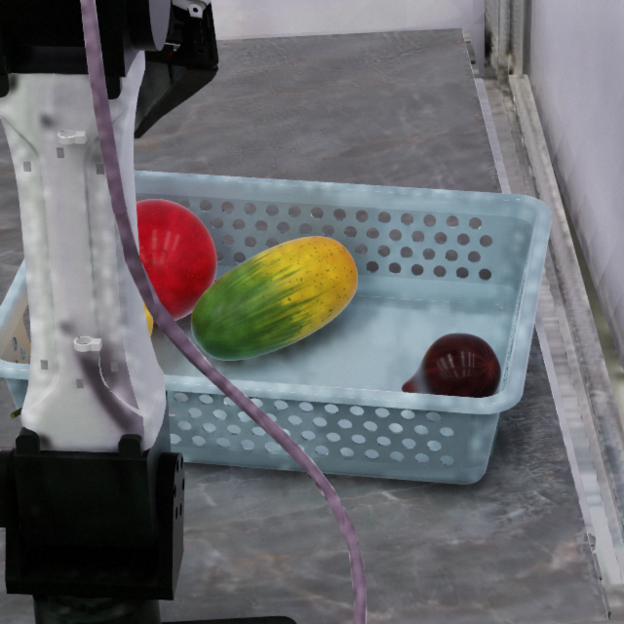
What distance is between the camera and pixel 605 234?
1.685m

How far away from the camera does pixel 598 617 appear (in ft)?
4.355

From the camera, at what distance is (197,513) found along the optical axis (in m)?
1.413

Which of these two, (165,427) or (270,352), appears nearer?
(165,427)

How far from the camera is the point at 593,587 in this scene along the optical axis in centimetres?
134.9

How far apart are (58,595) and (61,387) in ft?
0.374

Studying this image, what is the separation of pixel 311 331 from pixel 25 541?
37.0cm

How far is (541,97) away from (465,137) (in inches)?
6.60

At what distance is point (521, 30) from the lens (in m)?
1.941

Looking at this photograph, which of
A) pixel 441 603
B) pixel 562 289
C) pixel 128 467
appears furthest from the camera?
pixel 562 289

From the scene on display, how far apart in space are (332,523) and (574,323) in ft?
1.035

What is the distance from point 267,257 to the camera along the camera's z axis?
1.527m

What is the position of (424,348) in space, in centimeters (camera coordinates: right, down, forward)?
(7.0, 2.3, 154.5)

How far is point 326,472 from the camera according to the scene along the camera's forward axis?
1.437 meters

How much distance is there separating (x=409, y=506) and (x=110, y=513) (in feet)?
0.887

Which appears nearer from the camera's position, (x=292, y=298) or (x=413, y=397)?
(x=413, y=397)

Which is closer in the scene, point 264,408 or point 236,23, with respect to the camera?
point 264,408

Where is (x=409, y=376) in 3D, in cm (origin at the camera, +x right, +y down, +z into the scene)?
(6.0, 4.0, 151.9)

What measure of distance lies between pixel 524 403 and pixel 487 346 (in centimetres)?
5.0

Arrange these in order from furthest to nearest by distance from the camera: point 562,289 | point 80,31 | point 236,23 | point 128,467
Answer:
point 236,23 → point 562,289 → point 128,467 → point 80,31

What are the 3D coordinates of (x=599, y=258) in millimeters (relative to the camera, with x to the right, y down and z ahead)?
(200, -37, 1719)

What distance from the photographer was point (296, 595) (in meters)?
1.349

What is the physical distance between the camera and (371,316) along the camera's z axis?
157.7 cm
